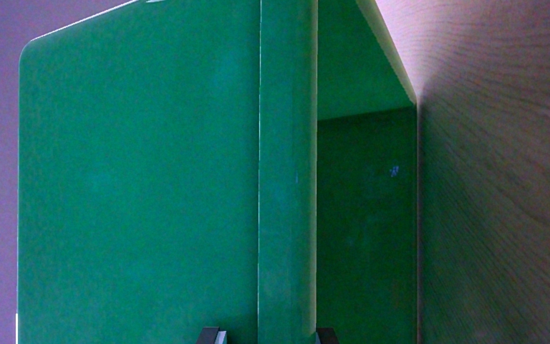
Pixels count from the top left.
Operator: depth from camera for the spot at pixel x=293, y=44
Round it.
Robot: 5 in
Operator: camera to the spot at pixel x=187, y=223 longer than camera to the spot at pixel x=346, y=17? Return a boolean.
Robot: False
Operator: Camera-to-spot at pixel x=525, y=301 range? Round it.
Robot: 10 in
Operator: Relative to the camera, is the spot at pixel x=187, y=322 nearer than the spot at pixel x=297, y=122? Return a boolean.
Robot: False
Operator: At what distance from the camera does the spot at pixel x=248, y=241 appear? Round it.
Robot: 6 in
Operator: If you stretched a string from the spot at pixel x=187, y=223 straight to the spot at pixel x=248, y=241, how long would it be? Round it.
Robot: 1 in
